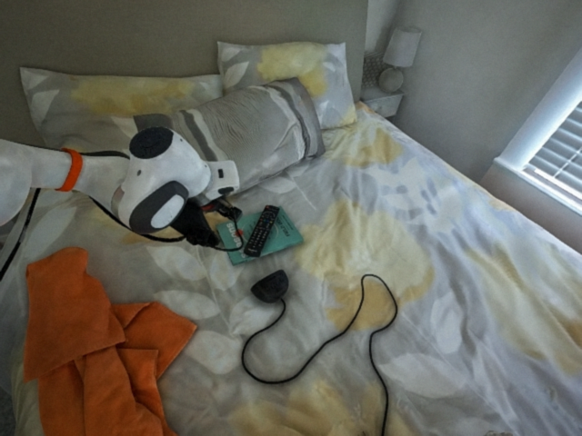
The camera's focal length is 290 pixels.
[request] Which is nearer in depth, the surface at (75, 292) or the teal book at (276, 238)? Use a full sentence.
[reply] Of the surface at (75, 292) and the teal book at (276, 238), the lower depth value goes to the surface at (75, 292).
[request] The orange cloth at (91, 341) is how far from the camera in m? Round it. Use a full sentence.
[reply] The distance from the camera to the orange cloth at (91, 341) is 0.58 m.
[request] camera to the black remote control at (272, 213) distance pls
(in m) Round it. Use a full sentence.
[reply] From the viewpoint of this photo, the black remote control at (272, 213) is 0.93 m away.
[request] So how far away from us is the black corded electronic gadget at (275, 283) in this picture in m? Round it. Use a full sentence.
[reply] Relative to the camera, the black corded electronic gadget at (275, 283) sits at a depth of 0.75 m.
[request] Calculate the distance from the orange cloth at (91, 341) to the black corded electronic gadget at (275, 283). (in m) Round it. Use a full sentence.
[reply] The orange cloth at (91, 341) and the black corded electronic gadget at (275, 283) sit about 0.41 m from each other.
